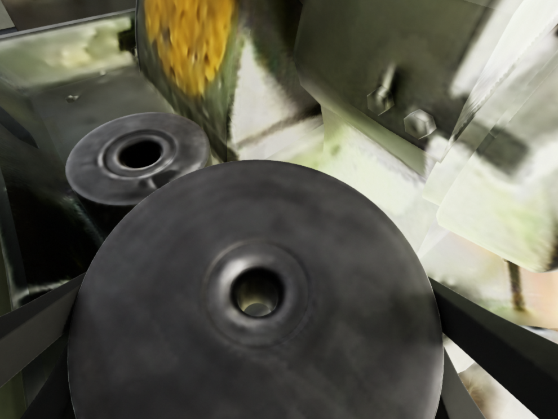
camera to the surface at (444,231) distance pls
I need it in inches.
8 inches.
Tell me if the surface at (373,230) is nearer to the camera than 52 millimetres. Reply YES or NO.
NO.
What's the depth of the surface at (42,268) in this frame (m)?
0.16 metres.
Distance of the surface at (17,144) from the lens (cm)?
23 centimetres.
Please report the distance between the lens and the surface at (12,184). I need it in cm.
19 centimetres.
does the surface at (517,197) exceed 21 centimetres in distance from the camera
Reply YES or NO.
NO.
